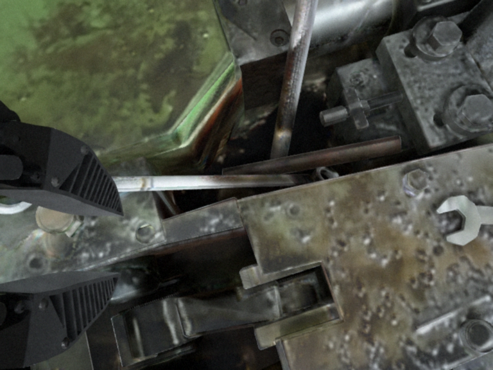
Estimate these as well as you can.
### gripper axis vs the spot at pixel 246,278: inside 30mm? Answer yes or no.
No

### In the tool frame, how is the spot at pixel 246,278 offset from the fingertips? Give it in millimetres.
right 62, down 25, forward 119

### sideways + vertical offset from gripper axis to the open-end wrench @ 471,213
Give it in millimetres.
right 230, up 24

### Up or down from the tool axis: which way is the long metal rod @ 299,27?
up

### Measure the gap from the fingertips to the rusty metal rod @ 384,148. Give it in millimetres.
256

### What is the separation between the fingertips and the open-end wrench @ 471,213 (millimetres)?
256

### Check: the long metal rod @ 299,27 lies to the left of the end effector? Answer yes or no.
No

